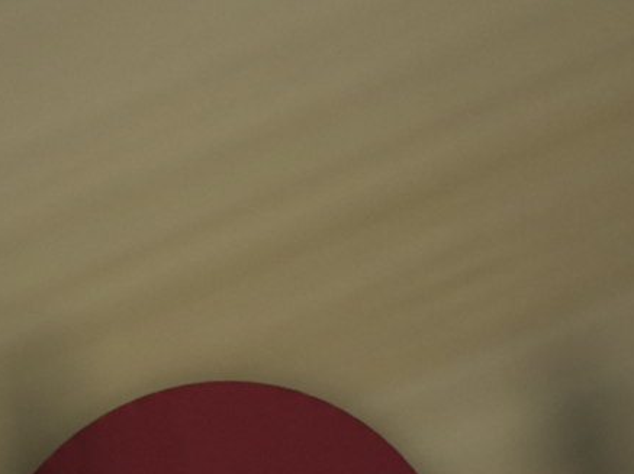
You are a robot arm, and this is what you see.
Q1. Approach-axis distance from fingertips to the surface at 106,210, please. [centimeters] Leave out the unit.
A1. 12.8

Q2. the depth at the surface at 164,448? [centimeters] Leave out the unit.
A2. 24.5

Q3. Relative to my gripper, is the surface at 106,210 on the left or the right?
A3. left

